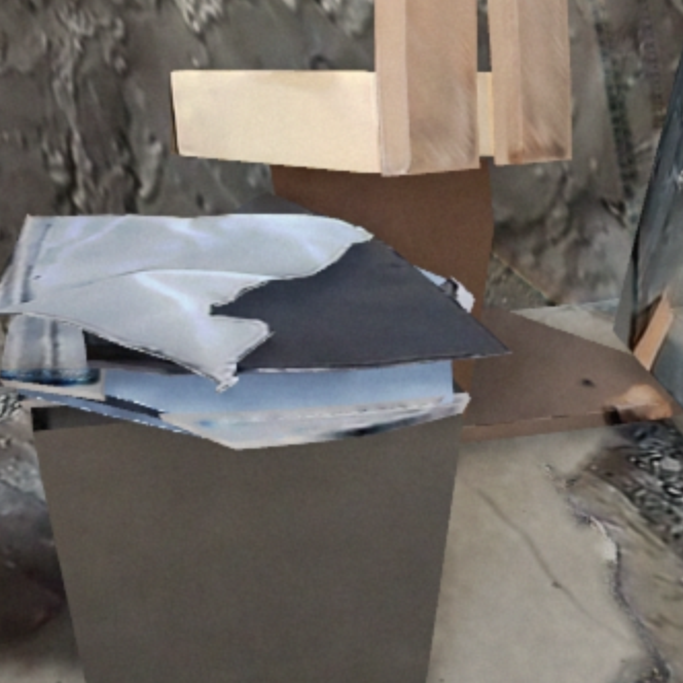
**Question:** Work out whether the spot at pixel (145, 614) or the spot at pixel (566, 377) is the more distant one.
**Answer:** The spot at pixel (566, 377)

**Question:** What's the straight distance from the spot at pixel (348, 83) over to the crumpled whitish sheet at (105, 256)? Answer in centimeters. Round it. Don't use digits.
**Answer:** Fourteen centimetres

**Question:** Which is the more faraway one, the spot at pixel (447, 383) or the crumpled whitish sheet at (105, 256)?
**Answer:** The crumpled whitish sheet at (105, 256)

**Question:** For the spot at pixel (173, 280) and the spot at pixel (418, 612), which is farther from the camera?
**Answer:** The spot at pixel (418, 612)

